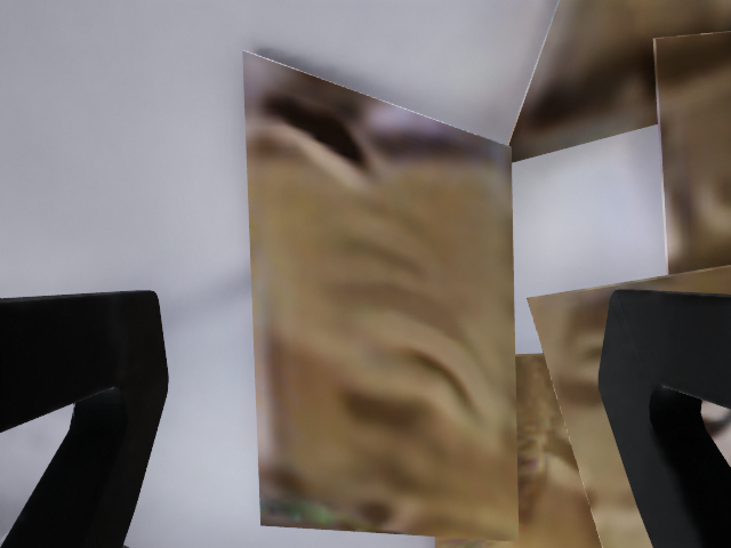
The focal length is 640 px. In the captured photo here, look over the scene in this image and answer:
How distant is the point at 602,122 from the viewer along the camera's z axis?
0.299 ft

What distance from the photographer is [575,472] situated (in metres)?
0.114

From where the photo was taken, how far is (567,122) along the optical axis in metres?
0.091

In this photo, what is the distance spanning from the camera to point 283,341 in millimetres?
105

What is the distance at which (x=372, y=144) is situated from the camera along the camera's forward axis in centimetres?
9.1

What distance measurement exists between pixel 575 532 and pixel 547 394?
0.031 meters

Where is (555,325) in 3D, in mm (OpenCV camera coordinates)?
(30, 8, 100)

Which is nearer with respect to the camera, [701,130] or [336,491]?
[701,130]

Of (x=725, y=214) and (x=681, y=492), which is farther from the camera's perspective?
(x=725, y=214)

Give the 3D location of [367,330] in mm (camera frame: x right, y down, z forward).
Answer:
(0, 9, 102)

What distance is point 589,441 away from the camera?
10.8 cm

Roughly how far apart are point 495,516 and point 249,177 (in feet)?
0.239

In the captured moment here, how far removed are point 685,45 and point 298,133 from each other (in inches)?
2.09

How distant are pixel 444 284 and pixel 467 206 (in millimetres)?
13

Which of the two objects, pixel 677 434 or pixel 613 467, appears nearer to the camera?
pixel 677 434

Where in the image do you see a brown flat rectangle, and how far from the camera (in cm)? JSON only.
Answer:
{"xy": [334, 284], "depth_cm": 10.0}

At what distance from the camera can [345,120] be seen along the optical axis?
0.090 metres

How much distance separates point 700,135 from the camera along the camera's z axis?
0.294ft
